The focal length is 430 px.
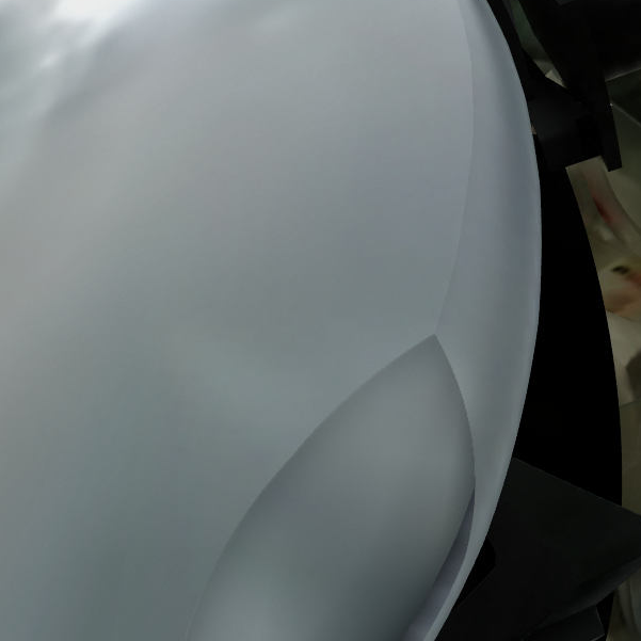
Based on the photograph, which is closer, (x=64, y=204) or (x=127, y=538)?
(x=127, y=538)

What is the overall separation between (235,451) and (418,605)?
0.011 meters

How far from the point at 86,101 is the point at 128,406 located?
3.52 inches

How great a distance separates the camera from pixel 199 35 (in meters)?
0.073

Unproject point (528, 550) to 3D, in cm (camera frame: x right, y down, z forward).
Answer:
(3.2, 3.5, 5.4)

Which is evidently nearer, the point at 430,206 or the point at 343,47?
the point at 430,206

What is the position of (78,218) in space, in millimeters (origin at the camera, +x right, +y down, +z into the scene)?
(-37, -15, 56)

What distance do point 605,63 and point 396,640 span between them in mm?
161

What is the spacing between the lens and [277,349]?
2.2 cm

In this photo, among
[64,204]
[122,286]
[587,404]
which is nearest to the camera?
[122,286]

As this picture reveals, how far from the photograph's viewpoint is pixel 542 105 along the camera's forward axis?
12.3 cm

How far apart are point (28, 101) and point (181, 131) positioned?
7.5cm

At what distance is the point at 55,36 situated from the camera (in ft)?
0.311

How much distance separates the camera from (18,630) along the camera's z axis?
0.014 meters

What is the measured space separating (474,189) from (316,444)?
0.016m

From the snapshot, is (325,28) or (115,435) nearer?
(115,435)

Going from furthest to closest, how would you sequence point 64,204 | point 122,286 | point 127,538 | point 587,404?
point 587,404 > point 64,204 > point 122,286 > point 127,538

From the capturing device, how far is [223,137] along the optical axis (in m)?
0.049

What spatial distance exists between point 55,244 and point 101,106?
44mm

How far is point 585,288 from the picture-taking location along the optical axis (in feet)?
0.414

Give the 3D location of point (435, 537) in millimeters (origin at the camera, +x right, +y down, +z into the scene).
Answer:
(5, 10, 17)

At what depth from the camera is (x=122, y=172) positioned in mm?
59

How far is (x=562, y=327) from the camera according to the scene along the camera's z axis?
4.84 inches
